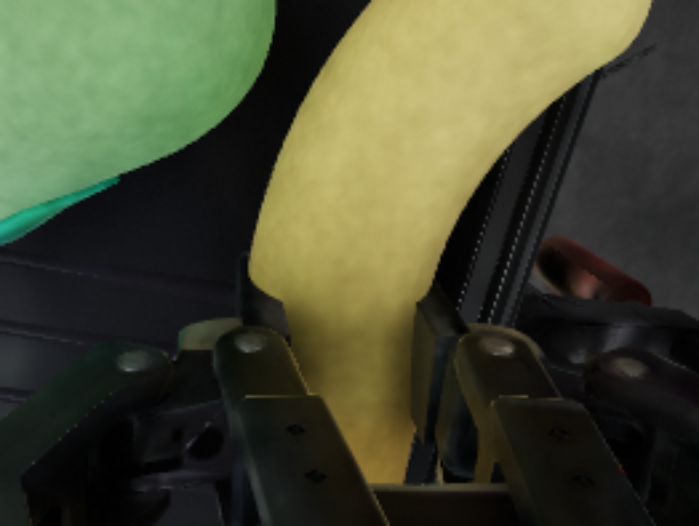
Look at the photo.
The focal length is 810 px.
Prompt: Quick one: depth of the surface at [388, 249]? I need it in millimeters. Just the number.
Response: 144

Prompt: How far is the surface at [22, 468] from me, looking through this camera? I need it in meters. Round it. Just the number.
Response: 0.09

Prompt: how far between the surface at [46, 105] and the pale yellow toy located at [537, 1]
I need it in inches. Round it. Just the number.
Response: 3

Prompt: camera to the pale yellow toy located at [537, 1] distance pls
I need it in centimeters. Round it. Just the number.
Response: 12

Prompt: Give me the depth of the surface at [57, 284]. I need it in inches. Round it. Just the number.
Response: 7

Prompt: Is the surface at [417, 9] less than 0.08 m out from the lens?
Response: no

